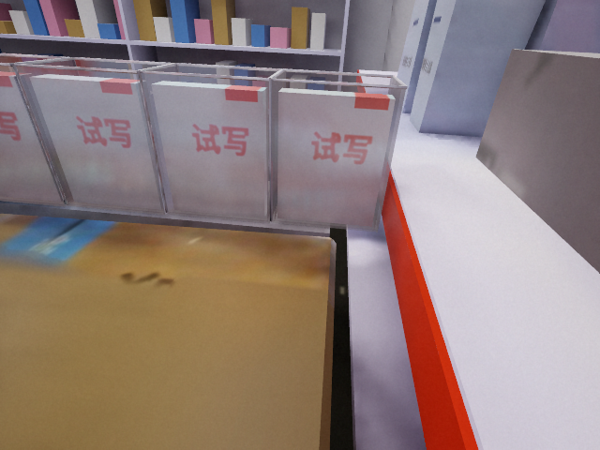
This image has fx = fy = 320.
Operator: How far from the camera would you say the spot at x=467, y=214 is? Roughly is fine. Don't use digits.
Robot: twenty-two centimetres
Operator: distance camera the spot at x=219, y=329
Roughly is fine. Don't use digits.
Robot: seventeen centimetres
Operator: From where this photo was taken, how far away is the spot at x=175, y=352? Roughly is fine. Don't use digits.
Robot: sixteen centimetres
Operator: Give an estimate of the distance between the spot at x=118, y=219 and the spot at x=587, y=351. Roughly is fine. Don't use digits.
Robot: thirty-three centimetres
Operator: For this image, is the spot at x=118, y=219 less than 62 centimetres away from the camera? Return a boolean.
Robot: true
